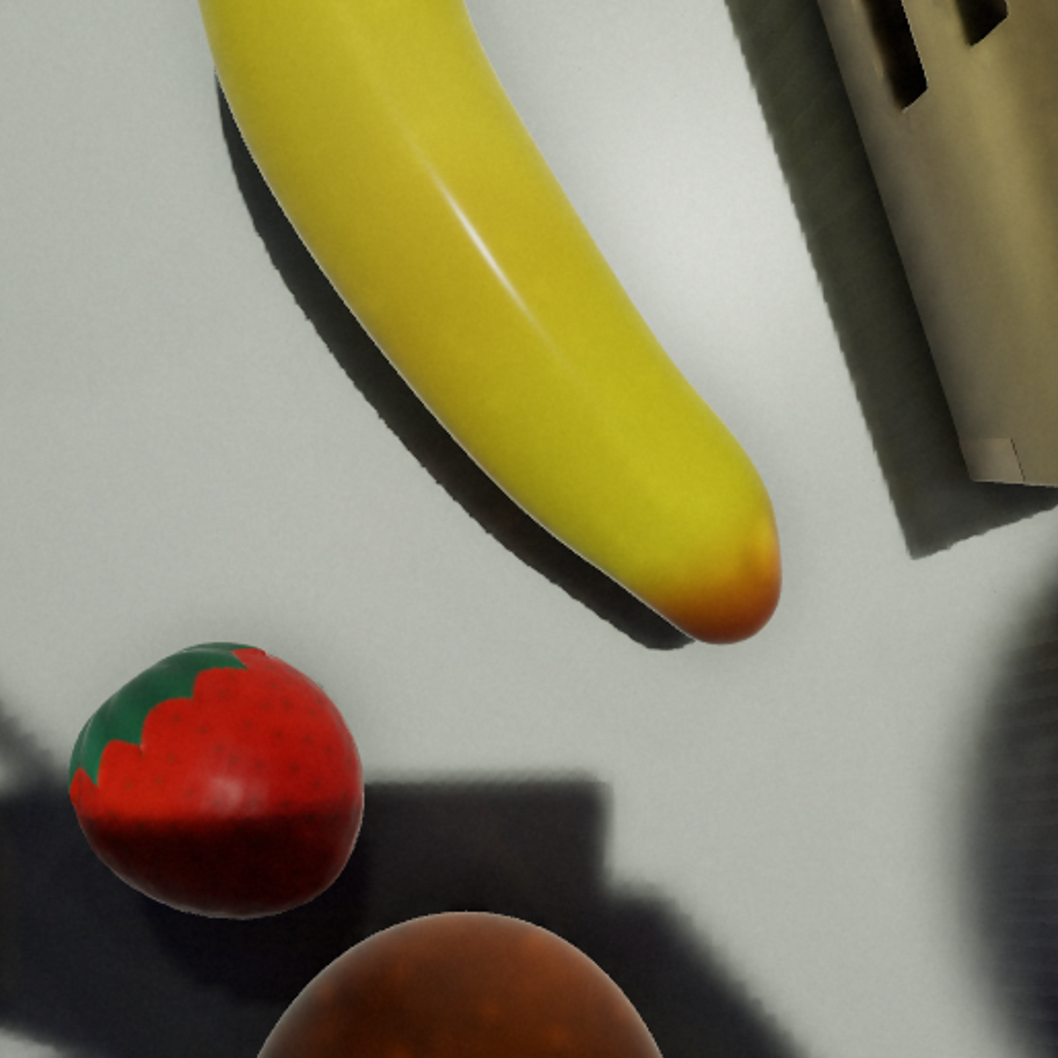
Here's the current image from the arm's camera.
Q1. Set the gripper width for the small red fruit at column 186, row 746: how wide is it?
A1. About 4.4 cm

Q2. Checking: how far is the yellow banana at column 443, row 175 from the small red fruit at column 186, row 746?
A2. About 8.5 cm

